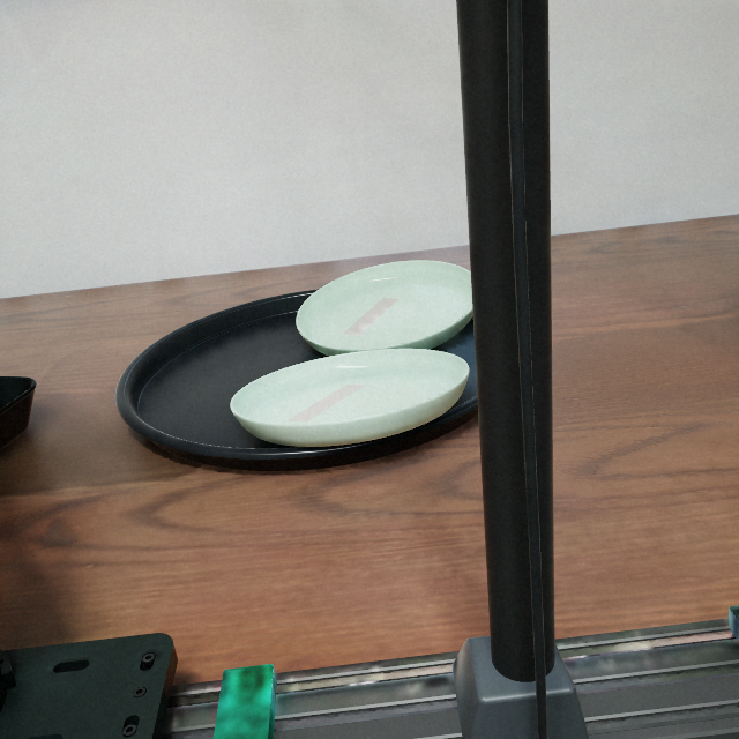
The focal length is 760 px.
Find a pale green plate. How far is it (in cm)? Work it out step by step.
Location: (282, 401)
Opposite edges: (235, 417), (467, 378)
Apparent span = √((467 - 235)² + (417 - 378)²) = 235 px
Physical span ≈ 18.2 cm
Distance from the camera = focal length × physical span / apparent span = 760 × 18.2 / 235 = 58.9 cm
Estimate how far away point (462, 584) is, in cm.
42.7
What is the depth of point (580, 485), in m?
0.502
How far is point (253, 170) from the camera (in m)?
0.995
